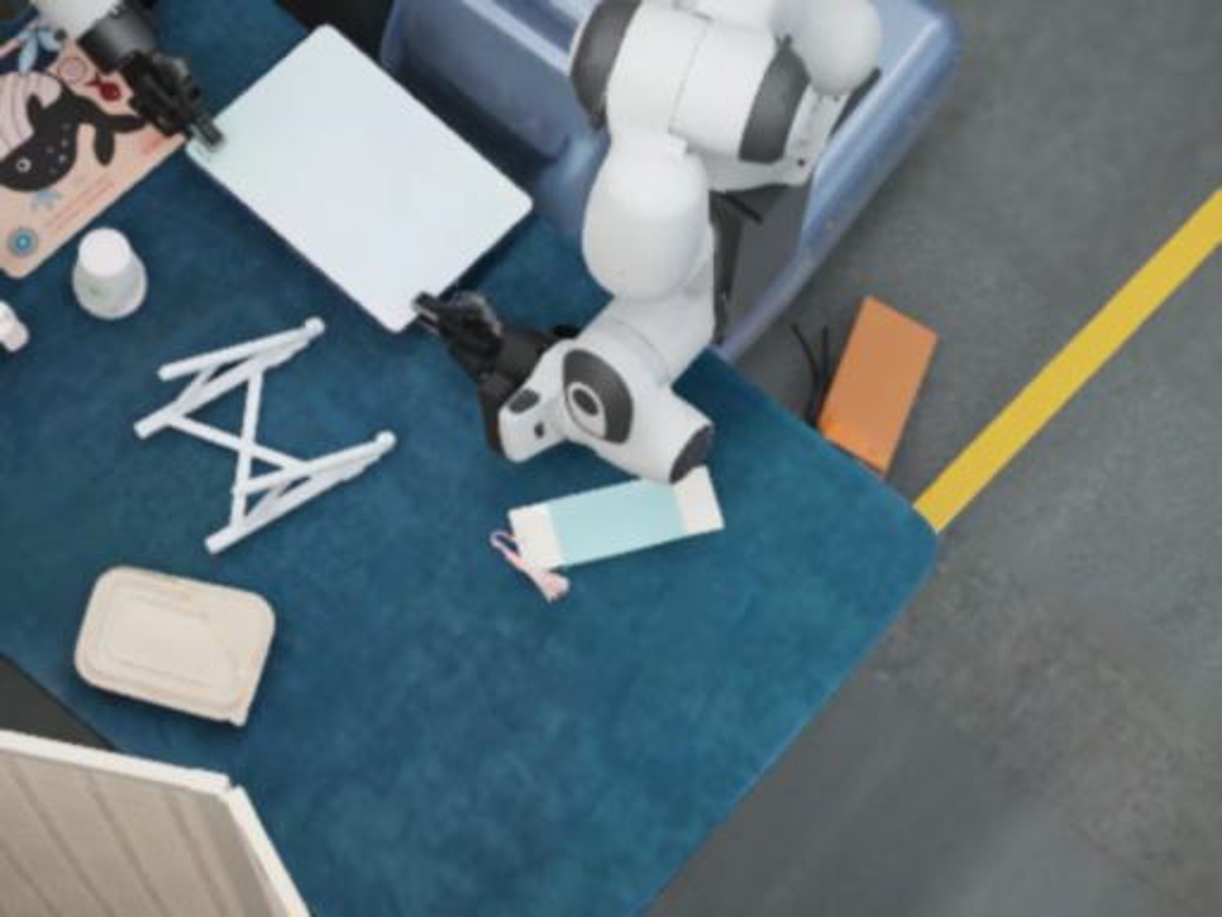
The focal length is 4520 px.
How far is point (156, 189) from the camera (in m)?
4.611
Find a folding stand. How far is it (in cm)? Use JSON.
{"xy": [270, 505], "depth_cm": 451.3}
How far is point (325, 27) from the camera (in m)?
4.610
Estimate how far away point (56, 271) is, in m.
4.584
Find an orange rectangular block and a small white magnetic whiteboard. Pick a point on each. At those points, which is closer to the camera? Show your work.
Orange rectangular block: pixel (891, 368), depth ≈ 532.0 cm
Small white magnetic whiteboard: pixel (349, 144), depth ≈ 455.6 cm
Compare the depths: 455.6 < 532.0
Closer to the camera: small white magnetic whiteboard
